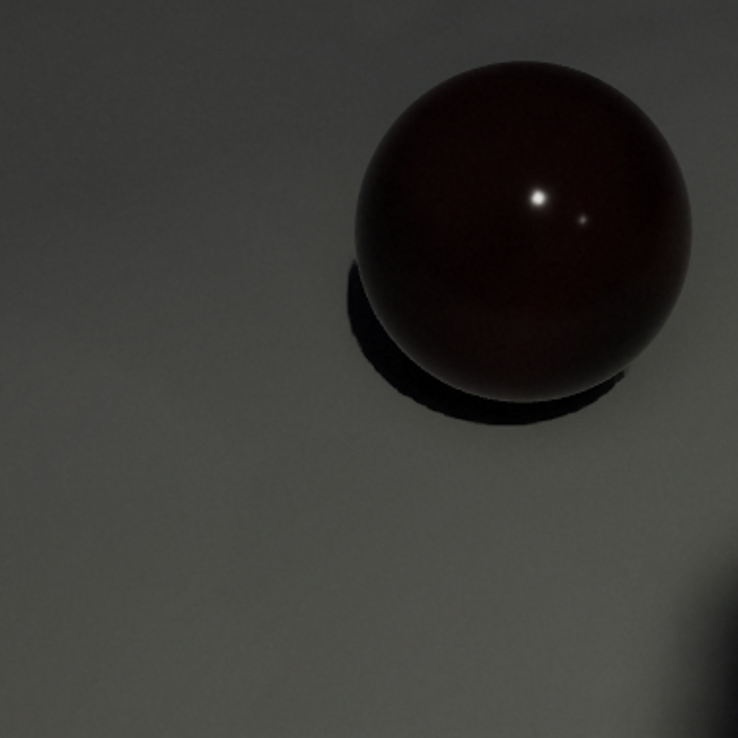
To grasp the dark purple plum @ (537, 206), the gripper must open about 4.8 cm.
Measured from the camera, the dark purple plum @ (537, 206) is 14.3 cm away.
